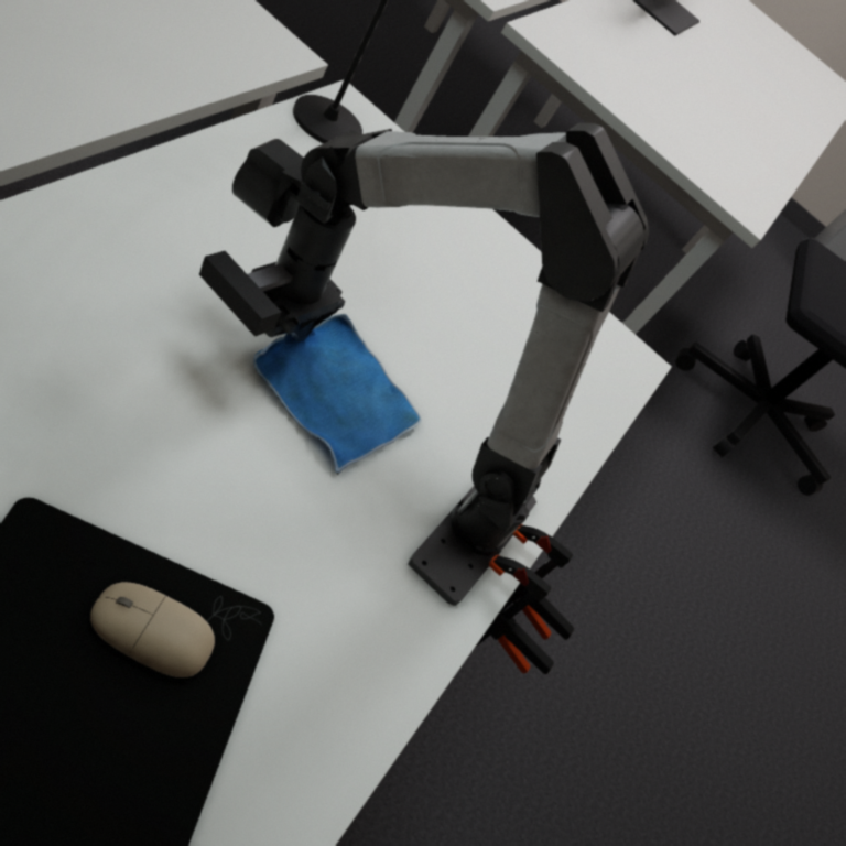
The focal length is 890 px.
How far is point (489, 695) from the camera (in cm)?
179.2
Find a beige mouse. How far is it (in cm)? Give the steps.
Position in the image: (180, 631)
Opposite edges: (96, 599), (208, 658)
Size in pixels = sqrt((208 - 96)^2 + (658 - 599)^2) = 127 px
Physical size: about 10.6 cm
Depth = focal length * physical size / size in pixels = 890 * 10.6 / 127 = 74.3 cm
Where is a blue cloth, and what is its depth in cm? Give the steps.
Position in the image: (338, 414)
Opposite edges: (300, 341), (378, 448)
Size in pixels = sqrt((378 - 300)^2 + (448 - 341)^2) = 132 px
Physical size: about 16.0 cm
Depth = focal length * physical size / size in pixels = 890 * 16.0 / 132 = 107.9 cm
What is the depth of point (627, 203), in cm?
74.5
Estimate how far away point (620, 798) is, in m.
1.794
